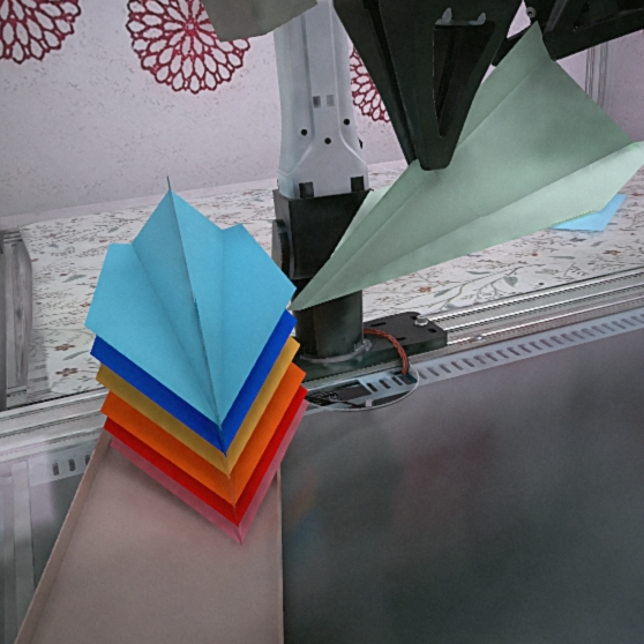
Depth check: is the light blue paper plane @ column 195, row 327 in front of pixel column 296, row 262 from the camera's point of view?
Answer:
Yes.
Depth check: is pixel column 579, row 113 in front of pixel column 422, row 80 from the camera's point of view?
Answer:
No.
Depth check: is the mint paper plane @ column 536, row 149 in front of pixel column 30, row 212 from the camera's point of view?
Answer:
Yes.
